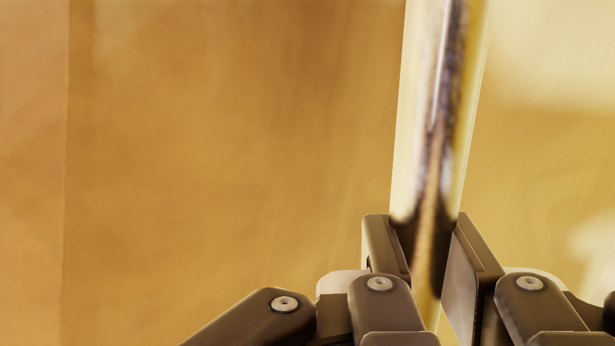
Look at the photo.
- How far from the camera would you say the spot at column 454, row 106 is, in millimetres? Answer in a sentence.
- The distance between the lens and the spot at column 454, row 106 is 131 mm.
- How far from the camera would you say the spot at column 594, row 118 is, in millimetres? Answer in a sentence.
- The distance between the lens and the spot at column 594, row 118 is 249 mm.
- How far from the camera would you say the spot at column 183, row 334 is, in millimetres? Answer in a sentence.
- The distance between the lens and the spot at column 183, row 334 is 170 mm.
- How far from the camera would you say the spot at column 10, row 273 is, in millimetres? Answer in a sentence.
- The distance between the lens and the spot at column 10, row 273 is 126 mm.
